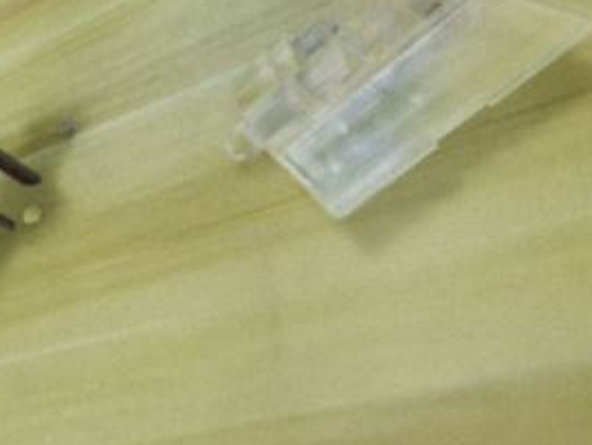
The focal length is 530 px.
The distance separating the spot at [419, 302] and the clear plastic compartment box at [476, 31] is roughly 134 millimeters.
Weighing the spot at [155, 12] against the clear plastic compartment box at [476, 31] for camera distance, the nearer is the clear plastic compartment box at [476, 31].
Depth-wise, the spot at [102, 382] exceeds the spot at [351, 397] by 50 millimeters.
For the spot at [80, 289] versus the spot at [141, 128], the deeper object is the spot at [141, 128].
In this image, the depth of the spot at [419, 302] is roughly 240 millimeters.
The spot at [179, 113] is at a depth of 364 millimeters.
